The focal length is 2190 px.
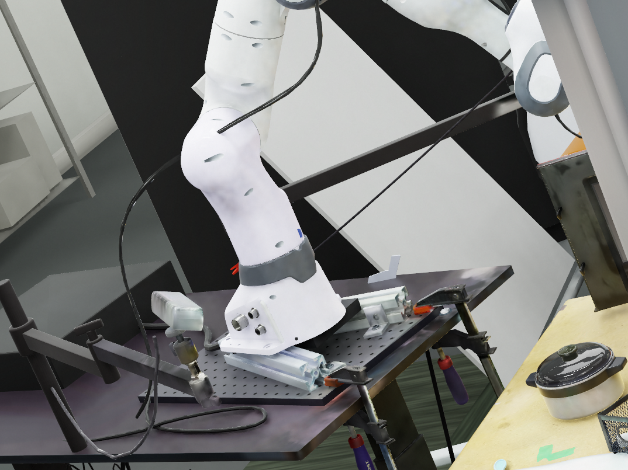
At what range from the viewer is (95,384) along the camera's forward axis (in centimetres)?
386.9

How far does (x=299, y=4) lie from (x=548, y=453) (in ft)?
2.460

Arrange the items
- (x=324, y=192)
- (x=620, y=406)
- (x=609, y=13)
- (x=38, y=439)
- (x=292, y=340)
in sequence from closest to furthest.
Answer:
(x=609, y=13), (x=620, y=406), (x=292, y=340), (x=38, y=439), (x=324, y=192)

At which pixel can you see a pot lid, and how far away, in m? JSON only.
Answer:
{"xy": [575, 358], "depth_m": 3.251}

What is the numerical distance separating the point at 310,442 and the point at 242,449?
12.6 cm

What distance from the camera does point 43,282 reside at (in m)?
4.336

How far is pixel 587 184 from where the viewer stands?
3480mm

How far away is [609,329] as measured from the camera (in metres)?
3.505

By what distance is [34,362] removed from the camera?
3534 millimetres

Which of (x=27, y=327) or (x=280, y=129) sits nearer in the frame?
(x=27, y=327)

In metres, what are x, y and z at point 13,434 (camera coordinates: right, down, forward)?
(-0.519, 0.345, 3.785)

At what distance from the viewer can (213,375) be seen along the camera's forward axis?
11.942ft

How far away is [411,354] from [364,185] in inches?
65.68

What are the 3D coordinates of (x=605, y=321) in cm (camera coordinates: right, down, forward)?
(47.3, 14.0, 354.3)

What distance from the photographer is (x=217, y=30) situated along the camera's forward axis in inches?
131.02

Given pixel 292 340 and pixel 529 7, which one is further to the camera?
pixel 292 340

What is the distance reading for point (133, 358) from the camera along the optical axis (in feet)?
10.139

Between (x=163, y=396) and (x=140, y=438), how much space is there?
0.417ft
